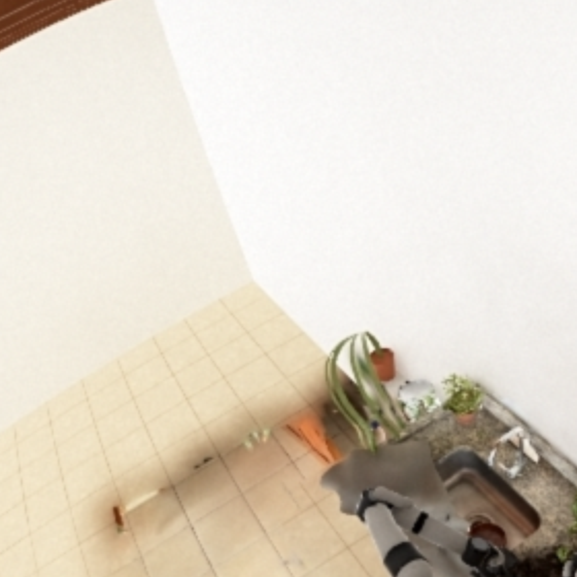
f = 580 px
What's the depth to the green strap-leaved plant located at x=380, y=371? Answer in a sentence.

In this image, the depth of the green strap-leaved plant located at x=380, y=371 is roughly 2.75 m.

Let me check the distance from the spot at x=382, y=446 to the green strap-leaved plant located at x=380, y=371. Answer in a sentence.

The distance from the spot at x=382, y=446 to the green strap-leaved plant located at x=380, y=371 is 0.74 m.

Depth of the spot at x=444, y=472 from the viewer? Answer in a sentence.

Relative to the camera, the spot at x=444, y=472 sits at a depth of 1.97 m.

